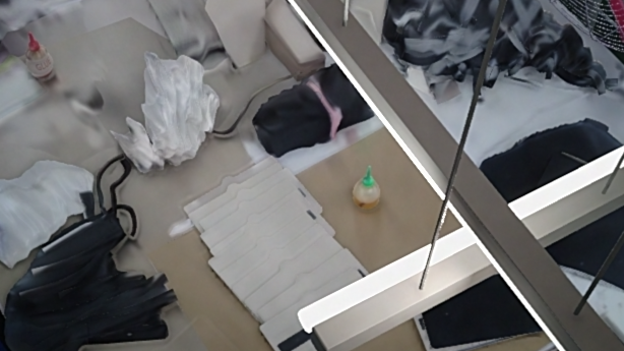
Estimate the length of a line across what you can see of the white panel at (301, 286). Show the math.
Actual span ≈ 23.8 cm
Opposite edges: (271, 300), (358, 261)
Span in the image = √((358 − 271)² + (300 − 261)²) = 95 px
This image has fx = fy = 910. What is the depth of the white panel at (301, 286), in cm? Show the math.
Distance from the camera = focal length × actual span / span in the image = 910 × 23.8 / 95 = 228.0 cm
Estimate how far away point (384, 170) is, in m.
2.40
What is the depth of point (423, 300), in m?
1.16
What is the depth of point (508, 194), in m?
2.35
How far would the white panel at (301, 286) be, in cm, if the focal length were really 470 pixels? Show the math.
Distance from the camera = focal length × actual span / span in the image = 470 × 23.8 / 95 = 117.7 cm
